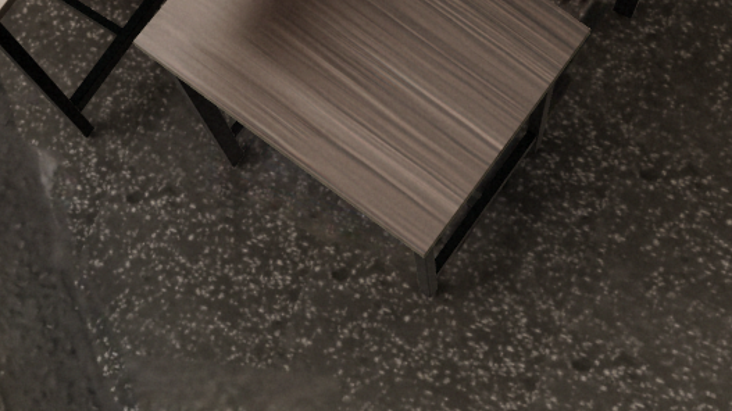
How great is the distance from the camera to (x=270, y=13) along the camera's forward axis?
132.2 centimetres

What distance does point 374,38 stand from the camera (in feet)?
4.29

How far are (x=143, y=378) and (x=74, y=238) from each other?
231mm

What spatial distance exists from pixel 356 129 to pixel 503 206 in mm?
467

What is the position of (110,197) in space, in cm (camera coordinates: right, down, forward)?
(-36.7, -1.0, 173.8)

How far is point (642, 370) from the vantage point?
5.298 feet

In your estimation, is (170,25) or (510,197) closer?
(170,25)

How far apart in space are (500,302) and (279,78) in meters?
0.53

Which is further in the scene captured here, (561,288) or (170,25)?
(561,288)

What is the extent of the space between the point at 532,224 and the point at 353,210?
0.856ft

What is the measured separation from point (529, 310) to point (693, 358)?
9.57 inches

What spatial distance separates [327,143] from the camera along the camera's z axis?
1.28 m

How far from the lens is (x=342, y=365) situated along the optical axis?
1.65 m

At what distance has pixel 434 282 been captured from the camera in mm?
1598

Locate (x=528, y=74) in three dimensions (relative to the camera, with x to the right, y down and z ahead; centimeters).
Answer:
(17.9, -14.5, 128.4)

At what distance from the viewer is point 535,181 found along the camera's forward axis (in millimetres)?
1696

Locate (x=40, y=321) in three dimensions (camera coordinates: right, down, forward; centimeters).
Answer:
(-45.7, 16.5, 170.4)

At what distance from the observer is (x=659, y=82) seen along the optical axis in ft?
5.66

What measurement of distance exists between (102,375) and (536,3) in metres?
0.81

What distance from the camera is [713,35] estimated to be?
1737mm
